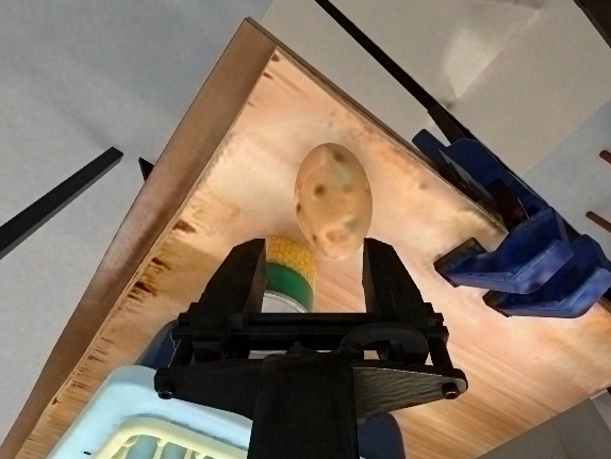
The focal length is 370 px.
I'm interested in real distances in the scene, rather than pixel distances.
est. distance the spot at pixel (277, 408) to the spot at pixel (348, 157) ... 0.121 m
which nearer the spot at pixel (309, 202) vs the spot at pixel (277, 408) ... the spot at pixel (277, 408)
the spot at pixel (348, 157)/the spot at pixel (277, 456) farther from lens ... the spot at pixel (348, 157)
